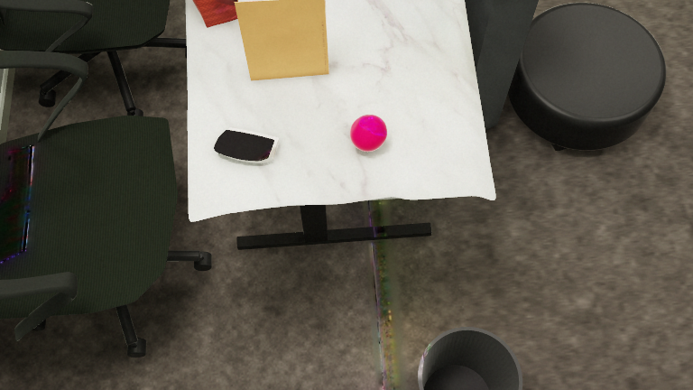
Point (513, 190) is how far from the camera? (Unit: m) 2.4 m.
Point (95, 201) is how far from the camera? (Unit: m) 1.9 m.
The pink ball-like fruit near (369, 132) is how far from the camera? (Unit: m) 1.6 m.
Point (641, 197) is how far from the camera? (Unit: m) 2.3 m.
Point (633, 40) is how far from the camera? (Unit: m) 2.3 m.
Point (72, 259) is how far from the camera? (Unit: m) 1.8 m.
